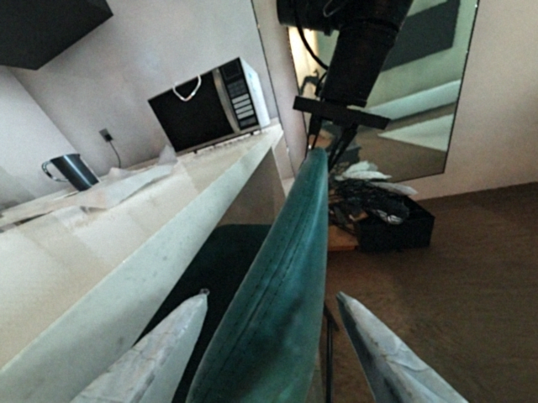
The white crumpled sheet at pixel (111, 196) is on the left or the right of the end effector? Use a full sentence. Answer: To bring the tool in line with the white crumpled sheet, nudge it left.
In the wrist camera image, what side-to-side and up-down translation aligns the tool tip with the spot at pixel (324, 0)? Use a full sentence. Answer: The planar move that aligns the end effector with the spot at pixel (324, 0) is 52mm to the right and 235mm up.
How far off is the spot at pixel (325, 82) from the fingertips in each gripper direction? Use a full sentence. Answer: The end effector reaches the spot at pixel (325, 82) with its fingertips after moving 68mm to the right, 182mm up and 121mm forward.
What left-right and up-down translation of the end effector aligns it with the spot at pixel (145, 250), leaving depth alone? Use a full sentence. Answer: The planar move that aligns the end effector with the spot at pixel (145, 250) is 81mm to the left and 20mm up.
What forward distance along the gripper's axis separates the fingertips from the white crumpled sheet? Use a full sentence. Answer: The white crumpled sheet lies ahead of the gripper tips, along the gripper axis, by 186mm.
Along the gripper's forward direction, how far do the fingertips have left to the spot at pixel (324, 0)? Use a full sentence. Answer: The along-axis distance from the fingertips to the spot at pixel (324, 0) works out to 87mm.
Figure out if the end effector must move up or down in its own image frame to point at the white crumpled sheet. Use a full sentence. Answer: For the jaws to point directly at the white crumpled sheet, the camera frame direction is up.
